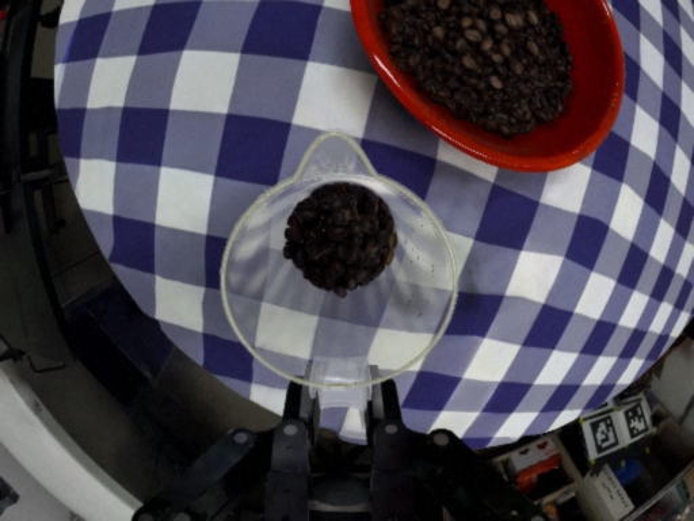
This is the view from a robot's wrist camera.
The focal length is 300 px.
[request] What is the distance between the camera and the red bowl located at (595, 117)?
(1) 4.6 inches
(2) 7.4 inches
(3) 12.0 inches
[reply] 1
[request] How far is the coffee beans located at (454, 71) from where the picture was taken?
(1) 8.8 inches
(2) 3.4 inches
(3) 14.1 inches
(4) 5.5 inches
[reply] 4
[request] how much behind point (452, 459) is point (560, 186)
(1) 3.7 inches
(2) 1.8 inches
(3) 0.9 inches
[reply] 1
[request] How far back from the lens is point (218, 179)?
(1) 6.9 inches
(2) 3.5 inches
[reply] 1
